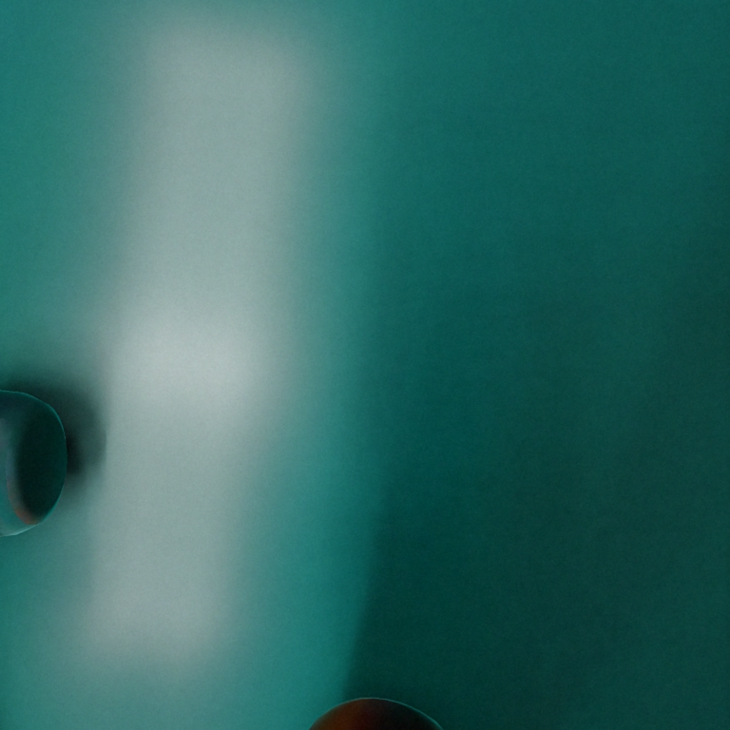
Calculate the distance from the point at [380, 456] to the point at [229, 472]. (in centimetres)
Approximately 2.8 cm
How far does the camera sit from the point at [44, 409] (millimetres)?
Approximately 123 mm
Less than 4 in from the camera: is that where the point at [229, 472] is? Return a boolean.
False
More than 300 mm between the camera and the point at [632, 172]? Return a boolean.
False
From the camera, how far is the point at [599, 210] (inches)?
Approximately 4.8 in
